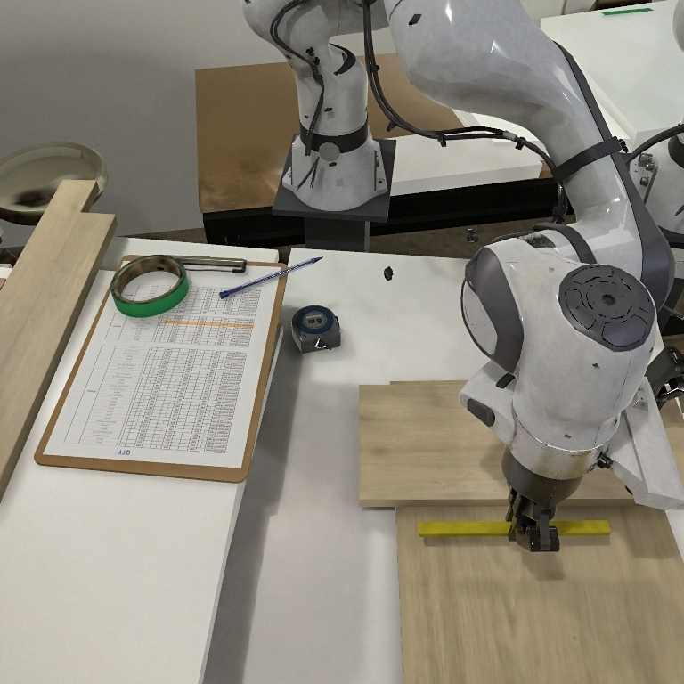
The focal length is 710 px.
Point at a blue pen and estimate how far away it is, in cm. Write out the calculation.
Position in the image: (227, 292)
Opposite edges: (219, 296), (323, 257)
Size in pixels = sqrt((323 - 219)**2 + (296 - 257)**2) = 111 px
True size ~ 14.6 cm
Distance = focal length * true size / size in pixels = 710 * 14.6 / 111 = 93.4 cm
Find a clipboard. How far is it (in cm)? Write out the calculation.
Position in the image: (175, 361)
Opposite edges: (81, 348), (266, 385)
Size in pixels = sqrt((266 - 81)**2 + (385 - 348)**2) = 189 px
True size ~ 22.8 cm
Distance = focal length * true size / size in pixels = 710 * 22.8 / 189 = 85.7 cm
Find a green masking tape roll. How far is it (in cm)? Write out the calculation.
Position in the image: (142, 307)
Opposite edges: (113, 298), (186, 273)
Size in pixels = sqrt((186 - 113)**2 + (298 - 273)**2) = 77 px
True size ~ 9.2 cm
Distance = focal length * true size / size in pixels = 710 * 9.2 / 77 = 84.8 cm
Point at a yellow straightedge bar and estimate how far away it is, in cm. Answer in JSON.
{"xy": [496, 529], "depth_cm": 76.0}
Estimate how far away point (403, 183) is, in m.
1.48
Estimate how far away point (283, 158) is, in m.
1.61
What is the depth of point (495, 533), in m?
0.76
